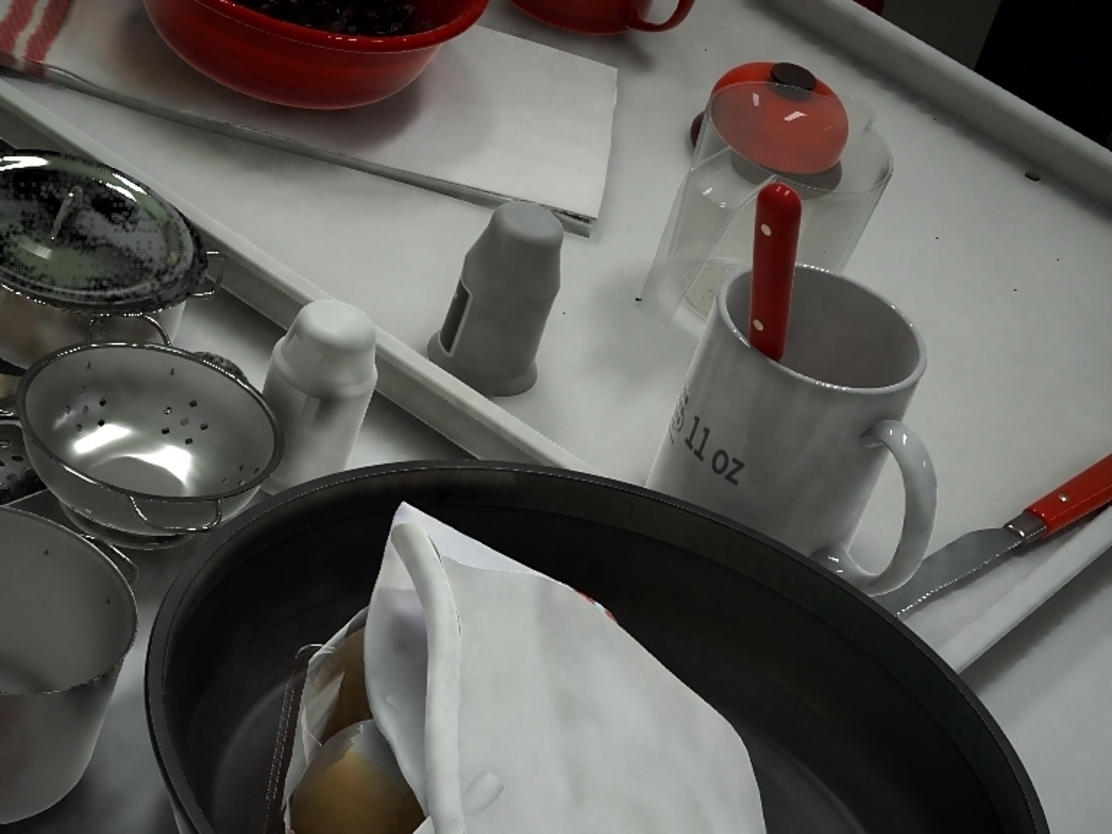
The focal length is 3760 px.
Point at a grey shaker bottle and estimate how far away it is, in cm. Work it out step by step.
Pixel: (508, 320)
Opposite edges: (451, 302), (542, 335)
Size in the image = √((542 − 451)² + (335 − 302)²) = 97 px
True size ≈ 3.8 cm
Depth = focal length × true size / size in the image = 3760 × 3.8 / 97 = 147.3 cm
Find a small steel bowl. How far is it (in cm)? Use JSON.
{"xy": [158, 477], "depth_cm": 137.1}
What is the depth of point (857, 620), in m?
1.345
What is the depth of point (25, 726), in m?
1.174
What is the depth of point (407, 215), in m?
1.571
